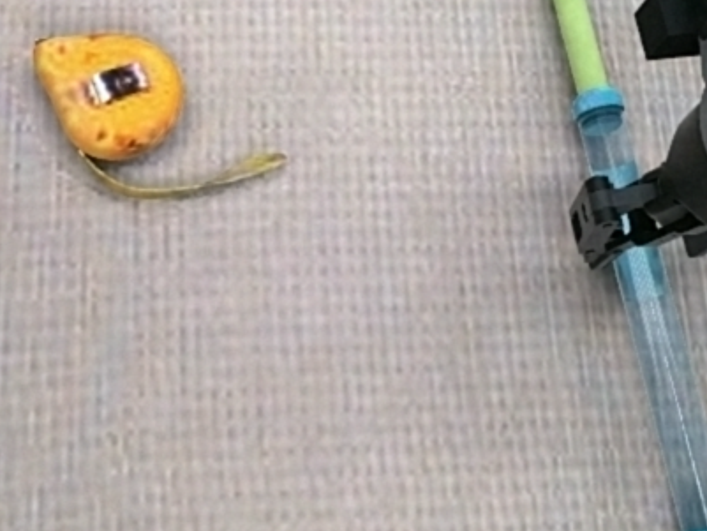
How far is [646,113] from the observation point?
71.4cm

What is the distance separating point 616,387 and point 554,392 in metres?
0.038

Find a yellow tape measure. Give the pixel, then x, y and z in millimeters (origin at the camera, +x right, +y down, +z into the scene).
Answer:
[117,90], at (-136, -101, 624)

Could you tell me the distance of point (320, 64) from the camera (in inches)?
27.17

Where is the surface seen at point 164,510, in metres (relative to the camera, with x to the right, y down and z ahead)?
(-0.103, 0.134, 0.600)

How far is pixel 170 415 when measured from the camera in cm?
61.5

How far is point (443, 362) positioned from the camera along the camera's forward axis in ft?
2.126

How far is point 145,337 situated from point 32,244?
0.087 metres

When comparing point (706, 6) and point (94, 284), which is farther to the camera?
point (94, 284)

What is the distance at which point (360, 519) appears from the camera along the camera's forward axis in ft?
2.019

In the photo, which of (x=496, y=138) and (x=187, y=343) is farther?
(x=496, y=138)

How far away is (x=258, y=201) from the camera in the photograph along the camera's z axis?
2.160 ft

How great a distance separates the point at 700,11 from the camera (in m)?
0.503

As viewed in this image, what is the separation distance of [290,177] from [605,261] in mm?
191

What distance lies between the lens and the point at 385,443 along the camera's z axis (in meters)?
0.629

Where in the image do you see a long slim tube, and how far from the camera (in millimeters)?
(676, 404), 631 millimeters

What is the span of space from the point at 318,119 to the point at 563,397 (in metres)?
0.222

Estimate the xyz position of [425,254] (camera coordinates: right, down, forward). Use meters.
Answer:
(0.043, -0.006, 0.665)
